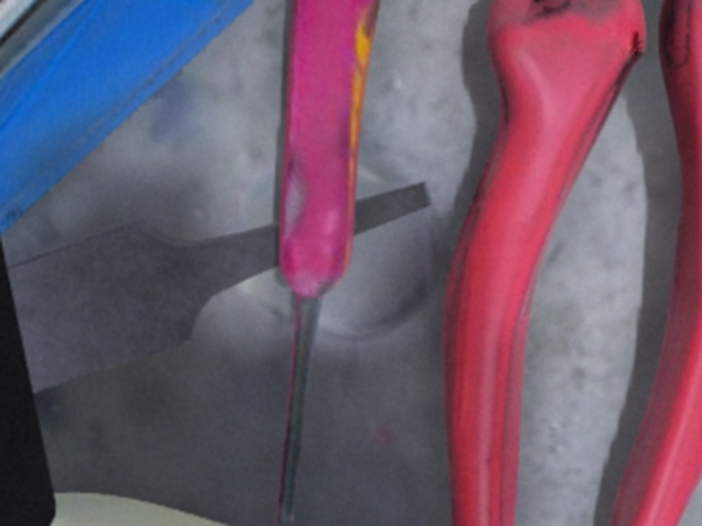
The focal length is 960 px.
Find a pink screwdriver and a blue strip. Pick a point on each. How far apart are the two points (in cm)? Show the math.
Pink screwdriver: pixel (319, 31), depth: about 18.0 cm
Blue strip: pixel (21, 153), depth: about 20.2 cm
Difference in the image plane: about 6.8 cm
Depth difference = 20.2 - 18.0 = 2.2 cm
Distance = sqrt(difference in the image plane^2 + depth difference^2) = sqrt(6.8^2 + 2.2^2) = 7.1 cm
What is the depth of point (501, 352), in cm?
19.9
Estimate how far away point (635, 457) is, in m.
0.214
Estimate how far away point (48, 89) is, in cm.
19.8
